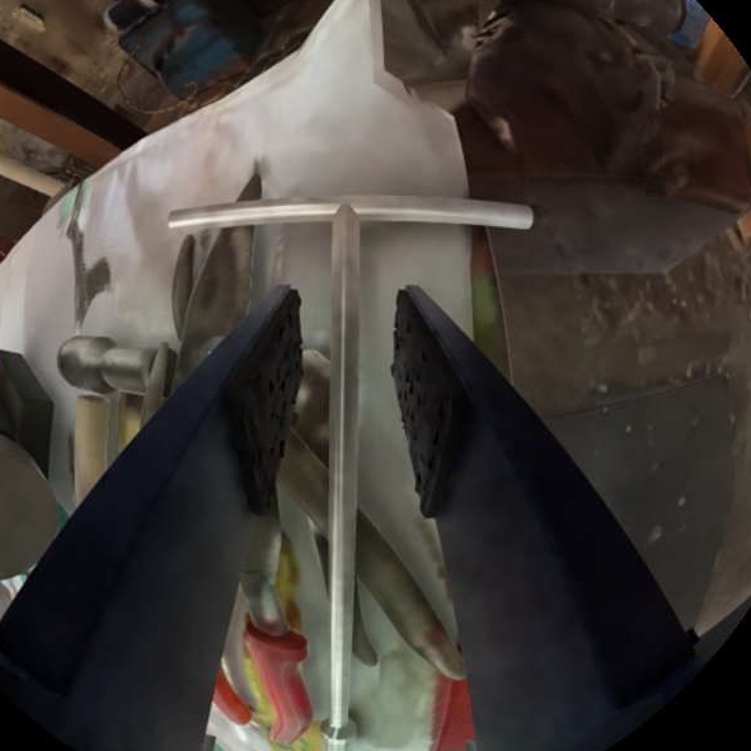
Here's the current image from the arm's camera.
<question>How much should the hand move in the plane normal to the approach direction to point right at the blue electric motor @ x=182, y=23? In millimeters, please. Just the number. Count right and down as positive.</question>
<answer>[-179, -262]</answer>
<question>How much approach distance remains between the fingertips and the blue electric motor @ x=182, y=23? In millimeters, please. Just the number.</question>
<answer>247</answer>
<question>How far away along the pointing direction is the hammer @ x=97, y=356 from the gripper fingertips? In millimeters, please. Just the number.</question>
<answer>34</answer>
